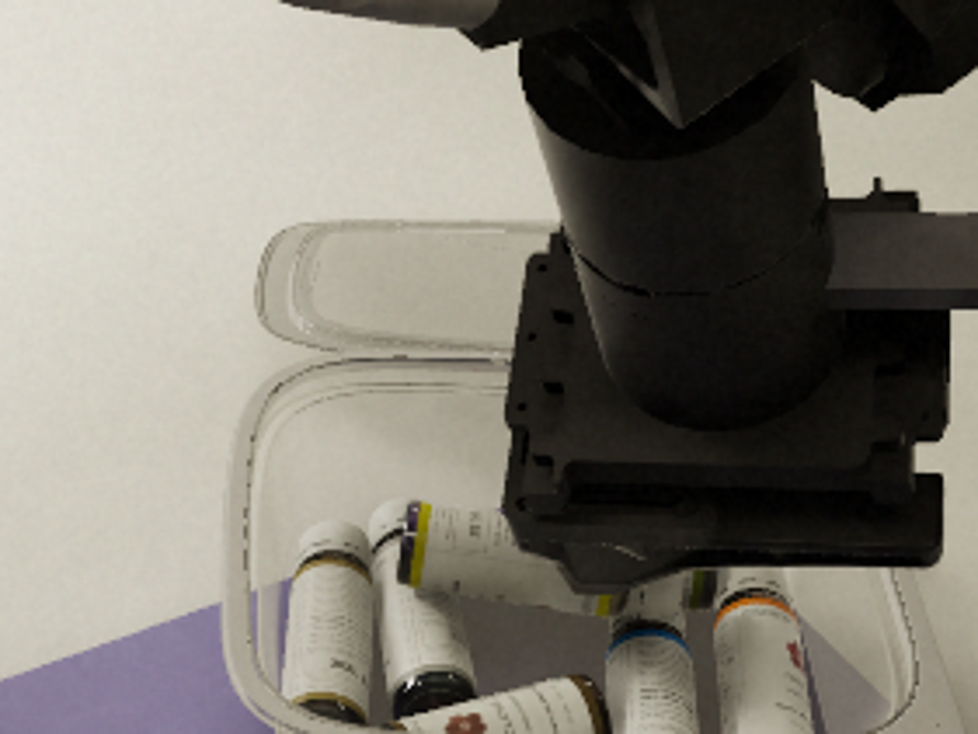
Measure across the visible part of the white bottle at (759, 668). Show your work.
Real size ≈ 2.3 cm
Edges: (717, 672), (803, 665)
Size in pixels = √((803 - 717)² + (672 - 665)²) = 86 px
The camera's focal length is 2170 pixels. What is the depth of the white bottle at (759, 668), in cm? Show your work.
Distance = focal length × real size / size in pixels = 2170 × 2.3 / 86 = 58.0 cm
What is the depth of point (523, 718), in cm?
57.2
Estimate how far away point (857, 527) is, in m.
0.49
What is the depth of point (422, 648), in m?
0.59
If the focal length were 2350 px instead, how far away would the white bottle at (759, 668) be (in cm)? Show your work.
Distance = focal length × real size / size in pixels = 2350 × 2.3 / 86 = 62.8 cm
